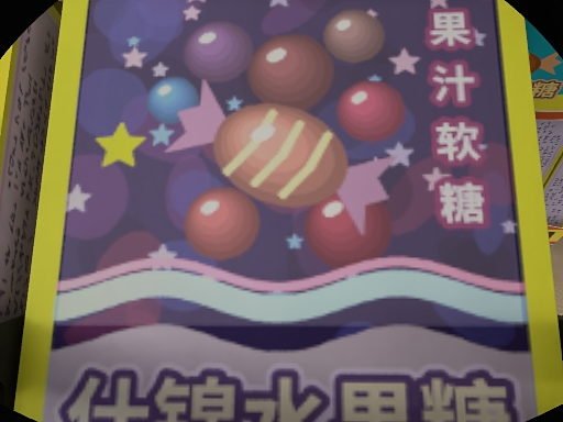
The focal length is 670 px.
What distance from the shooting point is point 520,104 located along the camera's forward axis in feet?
0.434

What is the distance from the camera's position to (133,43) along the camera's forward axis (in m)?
0.141

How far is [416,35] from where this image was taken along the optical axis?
0.138m

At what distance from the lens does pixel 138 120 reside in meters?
0.136

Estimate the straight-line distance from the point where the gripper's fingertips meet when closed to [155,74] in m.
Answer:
0.061

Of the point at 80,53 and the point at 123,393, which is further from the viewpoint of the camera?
the point at 80,53

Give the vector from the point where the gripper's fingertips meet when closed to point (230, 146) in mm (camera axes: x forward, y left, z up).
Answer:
(1, 11, 39)

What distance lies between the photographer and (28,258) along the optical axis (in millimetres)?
146

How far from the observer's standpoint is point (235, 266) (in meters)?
0.126

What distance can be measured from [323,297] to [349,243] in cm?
1.1

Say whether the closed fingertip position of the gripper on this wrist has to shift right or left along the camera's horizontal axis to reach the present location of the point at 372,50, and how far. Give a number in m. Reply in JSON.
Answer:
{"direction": "right", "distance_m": 0.018}

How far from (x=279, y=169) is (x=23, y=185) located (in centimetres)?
5.7

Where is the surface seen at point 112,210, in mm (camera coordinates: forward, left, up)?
(130, 33, 0)

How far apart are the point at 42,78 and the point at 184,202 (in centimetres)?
5.3

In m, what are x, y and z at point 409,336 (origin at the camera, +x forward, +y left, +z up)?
(0.120, -0.023, -0.023)

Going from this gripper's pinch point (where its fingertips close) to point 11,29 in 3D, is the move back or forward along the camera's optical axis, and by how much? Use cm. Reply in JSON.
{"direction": "back", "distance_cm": 11.6}

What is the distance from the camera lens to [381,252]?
125mm

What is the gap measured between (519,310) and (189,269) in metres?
0.060

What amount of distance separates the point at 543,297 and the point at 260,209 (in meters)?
0.054

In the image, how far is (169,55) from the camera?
140mm

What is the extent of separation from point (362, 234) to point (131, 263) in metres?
0.044

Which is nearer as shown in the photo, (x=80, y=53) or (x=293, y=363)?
(x=293, y=363)

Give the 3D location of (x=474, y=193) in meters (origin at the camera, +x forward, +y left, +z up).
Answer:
(0.128, -0.037, 0.003)

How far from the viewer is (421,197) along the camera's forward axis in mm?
128
